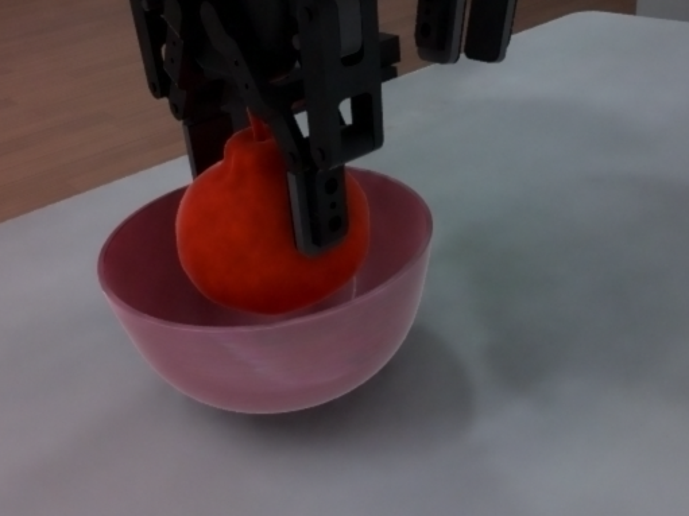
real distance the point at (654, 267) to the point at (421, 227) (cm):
15.5
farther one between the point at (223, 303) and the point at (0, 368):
point at (0, 368)
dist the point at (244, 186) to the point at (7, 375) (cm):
18.0
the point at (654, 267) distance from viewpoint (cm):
41.6
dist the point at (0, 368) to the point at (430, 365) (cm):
22.3
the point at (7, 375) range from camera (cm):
38.8
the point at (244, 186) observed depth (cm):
30.6
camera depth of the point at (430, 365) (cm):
36.2
